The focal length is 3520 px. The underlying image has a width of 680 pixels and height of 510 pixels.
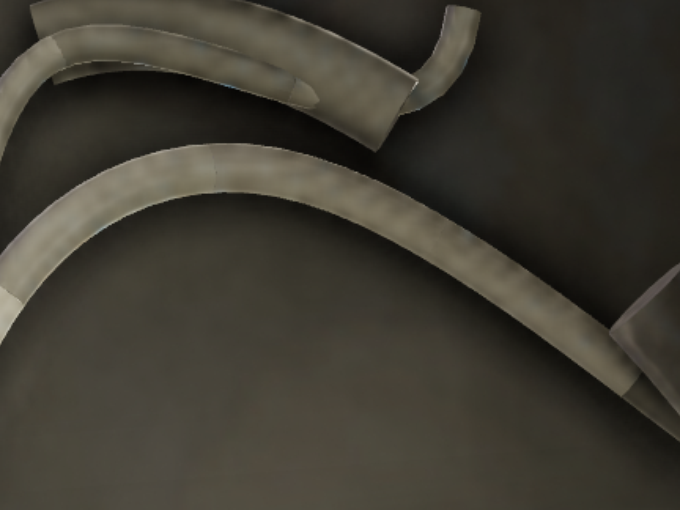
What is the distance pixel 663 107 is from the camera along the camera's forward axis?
0.592m

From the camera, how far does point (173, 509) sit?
0.580 m

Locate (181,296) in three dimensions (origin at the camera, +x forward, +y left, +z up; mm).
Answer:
(582, 26, -7)

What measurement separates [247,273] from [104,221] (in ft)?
0.113

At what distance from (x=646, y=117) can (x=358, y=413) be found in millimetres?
70

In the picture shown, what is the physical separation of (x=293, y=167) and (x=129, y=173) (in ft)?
0.091

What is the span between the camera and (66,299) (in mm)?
580

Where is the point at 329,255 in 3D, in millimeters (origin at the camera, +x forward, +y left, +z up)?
(585, 2, 0)

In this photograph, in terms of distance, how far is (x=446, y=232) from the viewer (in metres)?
0.575

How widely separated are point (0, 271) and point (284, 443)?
0.061 m

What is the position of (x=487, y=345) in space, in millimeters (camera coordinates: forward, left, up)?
(586, -25, -15)

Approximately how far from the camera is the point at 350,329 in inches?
23.01

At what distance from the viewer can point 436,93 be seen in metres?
0.581

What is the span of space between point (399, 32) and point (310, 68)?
0.072ft

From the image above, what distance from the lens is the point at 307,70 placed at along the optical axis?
0.573m

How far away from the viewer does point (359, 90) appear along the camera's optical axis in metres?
0.573

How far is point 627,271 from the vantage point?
589 mm

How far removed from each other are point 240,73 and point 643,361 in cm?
8.1
